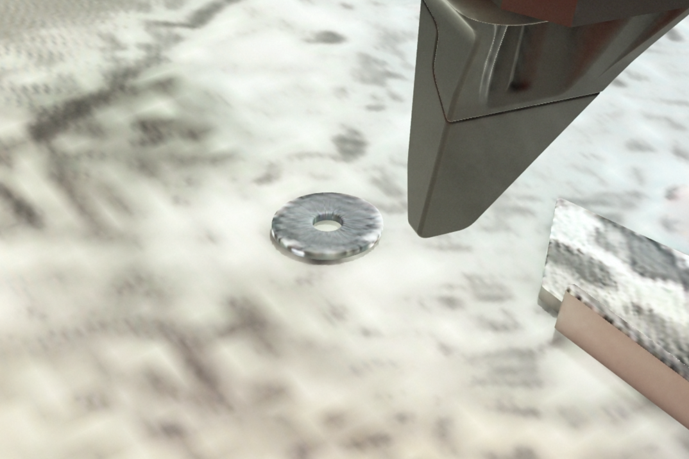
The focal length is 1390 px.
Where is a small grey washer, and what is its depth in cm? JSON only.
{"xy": [294, 220], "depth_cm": 30.0}
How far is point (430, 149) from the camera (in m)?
0.215
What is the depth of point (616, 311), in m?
0.279
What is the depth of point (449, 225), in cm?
23.4
